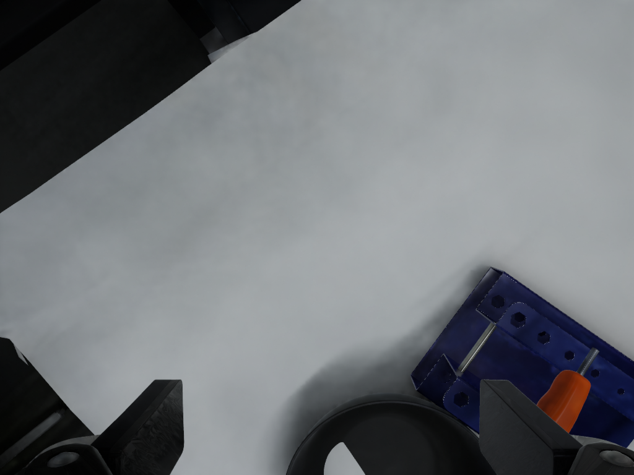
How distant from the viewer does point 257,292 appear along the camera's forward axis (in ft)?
1.273

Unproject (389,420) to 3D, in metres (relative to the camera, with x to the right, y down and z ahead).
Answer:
(0.065, 0.165, 0.385)

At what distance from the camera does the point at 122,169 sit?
37.2cm

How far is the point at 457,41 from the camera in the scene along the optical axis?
36.9cm

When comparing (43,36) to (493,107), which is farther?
(43,36)

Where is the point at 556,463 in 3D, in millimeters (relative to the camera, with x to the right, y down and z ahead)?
(47, 44, 84)

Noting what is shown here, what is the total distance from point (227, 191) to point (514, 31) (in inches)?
11.22

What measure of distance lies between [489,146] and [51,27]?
411 mm

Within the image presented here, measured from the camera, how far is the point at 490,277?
37.5cm

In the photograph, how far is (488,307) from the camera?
1.132 ft

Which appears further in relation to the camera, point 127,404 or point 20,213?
point 127,404

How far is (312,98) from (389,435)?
310 mm

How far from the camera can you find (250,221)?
38.7 cm

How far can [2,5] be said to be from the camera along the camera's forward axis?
0.377 meters

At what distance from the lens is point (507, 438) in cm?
10.4

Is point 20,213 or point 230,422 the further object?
point 230,422

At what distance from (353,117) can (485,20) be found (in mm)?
139
